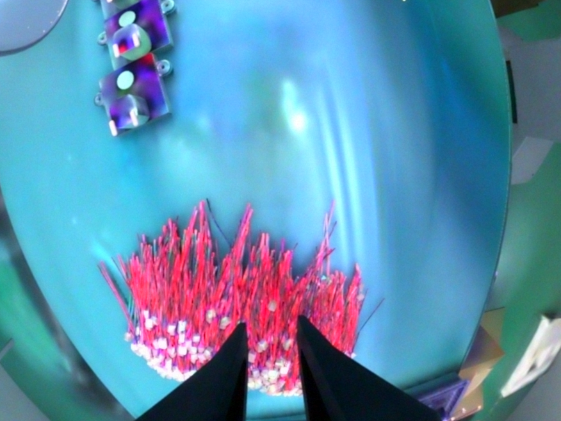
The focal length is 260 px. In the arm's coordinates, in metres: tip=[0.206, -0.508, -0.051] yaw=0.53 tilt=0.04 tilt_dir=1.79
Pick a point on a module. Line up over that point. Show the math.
Module: at (139, 22)
Spot straight below the gripper: (269, 284)
Offset right in the image ≈ -0.063 m
Offset up in the image ≈ 0.153 m
Image right, in the arm's axes = (cos(yaw), sin(yaw)) = (cos(0.53), sin(0.53)) = (0.863, 0.506)
Image up, in the arm's axes = (-sin(yaw), cos(yaw)) = (-0.506, 0.863)
Move = offset right × image right + offset up × image up = -0.063 × (0.863, 0.506) + 0.153 × (-0.506, 0.863) = (-0.132, 0.100) m
New position = tip + move = (0.206, -0.508) + (-0.132, 0.100) = (0.074, -0.408) m
Distance to move = √((-0.132)² + 0.100²) = 0.166 m
Already lined up (within 0.02 m)? 0.166 ≥ 0.02, so no
